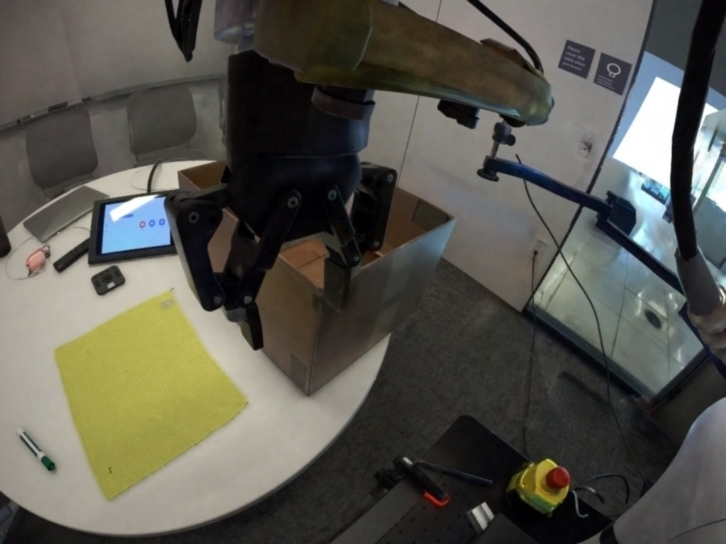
(1) For this image, determine the depth of the silver laptop at <65, 208>.
(A) 82.6 centimetres
(B) 42.1 centimetres
(C) 162.1 centimetres
(D) 21.5 centimetres
Solution: (A) 82.6 centimetres
(2) The stop button at <549, 486> — depth?
(A) 36.1 centimetres
(B) 23.1 centimetres
(C) 56.5 centimetres
(D) 88.4 centimetres
Solution: (A) 36.1 centimetres
(3) Which is nearer to the camera, would you say: point <5, 246> or the yellow cloth at <134, 372>?
(A) the yellow cloth at <134, 372>
(B) point <5, 246>
Solution: (A) the yellow cloth at <134, 372>
